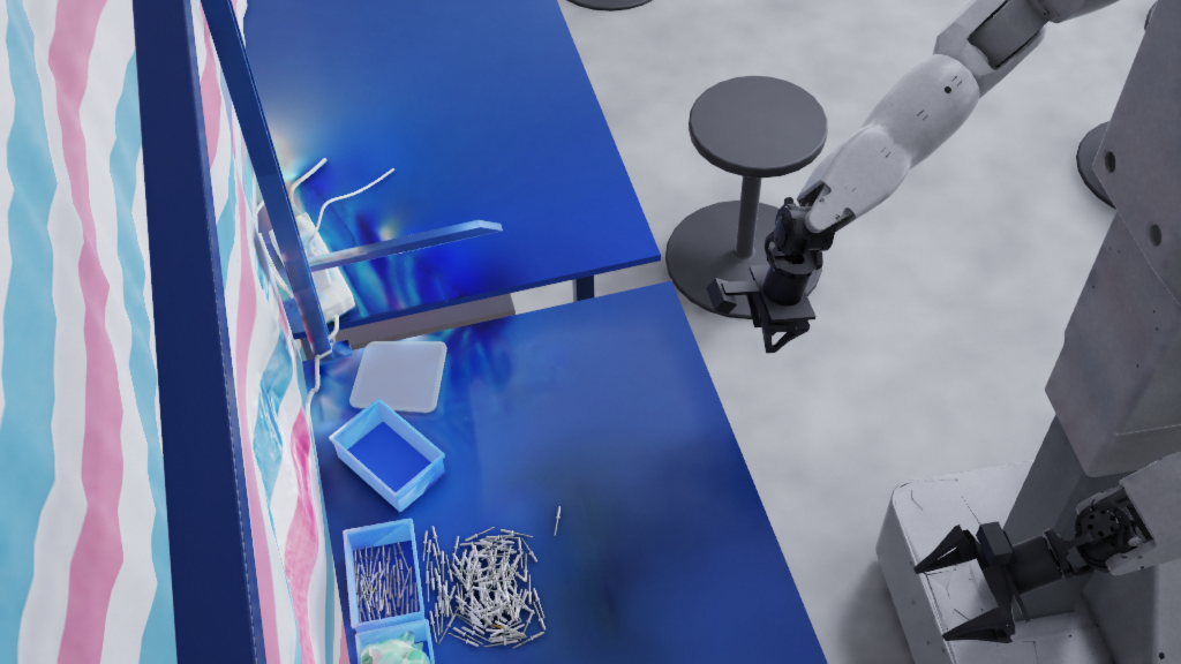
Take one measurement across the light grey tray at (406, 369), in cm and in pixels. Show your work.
Actual size ≈ 13.1 cm
Endpoints: (357, 372), (441, 378)
Size in pixels = √((441 - 357)² + (378 - 372)²) = 84 px
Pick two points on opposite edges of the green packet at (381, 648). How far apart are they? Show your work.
Actual size ≈ 7.2 cm
Endpoints: (361, 654), (413, 640)
Size in pixels = √((413 - 361)² + (654 - 640)²) = 54 px
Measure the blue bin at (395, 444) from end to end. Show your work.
Actual size ≈ 15.2 cm
Endpoints: (351, 419), (428, 488)
Size in pixels = √((428 - 351)² + (488 - 419)²) = 103 px
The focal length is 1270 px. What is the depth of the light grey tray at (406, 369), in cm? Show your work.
Depth = focal length × actual size / size in pixels = 1270 × 13.1 / 84 = 198.1 cm
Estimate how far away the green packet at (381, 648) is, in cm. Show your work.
Depth = focal length × actual size / size in pixels = 1270 × 7.2 / 54 = 169.3 cm
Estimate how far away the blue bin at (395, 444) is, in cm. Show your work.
Depth = focal length × actual size / size in pixels = 1270 × 15.2 / 103 = 187.4 cm
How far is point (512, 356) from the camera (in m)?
1.976
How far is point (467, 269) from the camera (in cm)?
209.1
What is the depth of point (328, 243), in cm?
213.3
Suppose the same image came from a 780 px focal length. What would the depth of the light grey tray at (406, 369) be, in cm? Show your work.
Depth = focal length × actual size / size in pixels = 780 × 13.1 / 84 = 121.6 cm
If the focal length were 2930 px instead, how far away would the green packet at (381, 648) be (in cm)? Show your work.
Depth = focal length × actual size / size in pixels = 2930 × 7.2 / 54 = 390.7 cm
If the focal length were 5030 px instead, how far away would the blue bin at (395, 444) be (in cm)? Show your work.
Depth = focal length × actual size / size in pixels = 5030 × 15.2 / 103 = 742.3 cm
